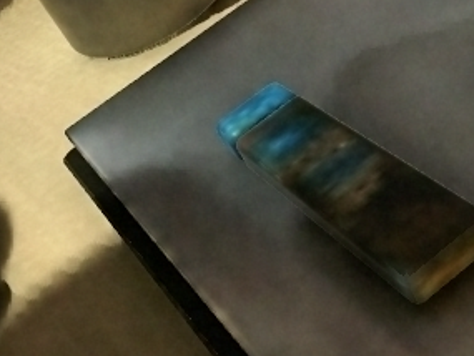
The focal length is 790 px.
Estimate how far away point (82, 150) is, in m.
0.220
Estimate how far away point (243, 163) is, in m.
0.187
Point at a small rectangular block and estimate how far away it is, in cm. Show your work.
Location: (301, 137)
Opposite edges: (320, 226), (384, 148)
Apparent size = sqrt((384 - 320)**2 + (226 - 148)**2) = 101 px
True size ~ 2.0 cm
Depth = focal length * true size / apparent size = 790 * 2.0 / 101 = 15.6 cm
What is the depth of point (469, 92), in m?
0.173
